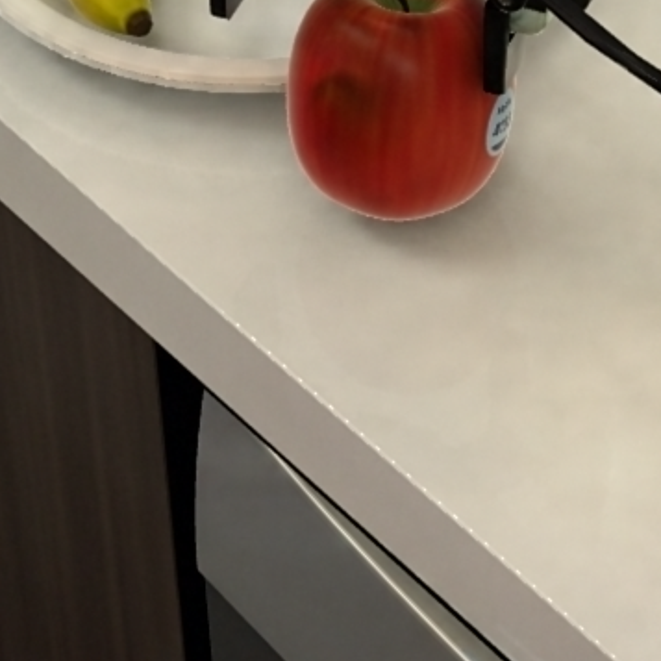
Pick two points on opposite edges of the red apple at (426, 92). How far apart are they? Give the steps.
Real size ≈ 7.1 cm
Edge pixels: (286, 92), (514, 92)
Size in the image = 514 − 286 = 228 px
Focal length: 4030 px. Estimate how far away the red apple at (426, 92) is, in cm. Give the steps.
Distance = focal length × real size / size in the image = 4030 × 7.1 / 228 = 125.5 cm
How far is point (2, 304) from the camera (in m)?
1.425
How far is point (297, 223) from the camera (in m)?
1.283
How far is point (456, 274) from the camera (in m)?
1.264
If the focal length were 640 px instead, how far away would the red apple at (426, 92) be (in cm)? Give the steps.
Distance = focal length × real size / size in the image = 640 × 7.1 / 228 = 19.9 cm
